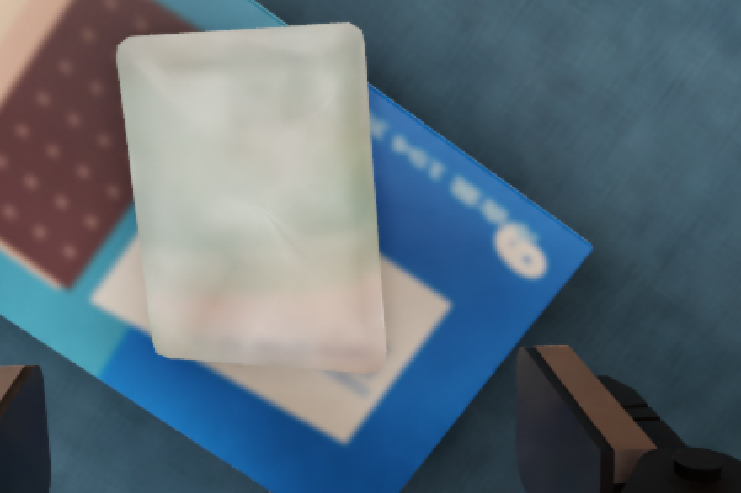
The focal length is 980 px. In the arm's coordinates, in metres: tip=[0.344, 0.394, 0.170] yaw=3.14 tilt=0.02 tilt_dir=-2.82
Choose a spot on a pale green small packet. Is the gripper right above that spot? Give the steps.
Pale green small packet: pixel (261, 202)
Where the gripper would land: (271, 275)
Gap right in the image ≈ -0.002 m
Gap up in the image ≈ 0.017 m
Image right, in the arm's axes = (cos(yaw), sin(yaw)) = (cos(3.14), sin(3.14)) = (-1.000, 0.002)
Image up, in the arm's axes = (-sin(yaw), cos(yaw)) = (-0.002, -1.000)
Move = gap right · image right + gap up · image up = -0.002 · (-1.000, 0.002) + 0.017 · (-0.002, -1.000) = (0.002, -0.017) m
New position = tip + move = (0.344, 0.394) + (0.002, -0.017) = (0.346, 0.377) m
Length of the move = √(0.002² + (-0.017)²) = 0.017 m
Lined up (within 0.02 m)? 0.017 < 0.02, so yes
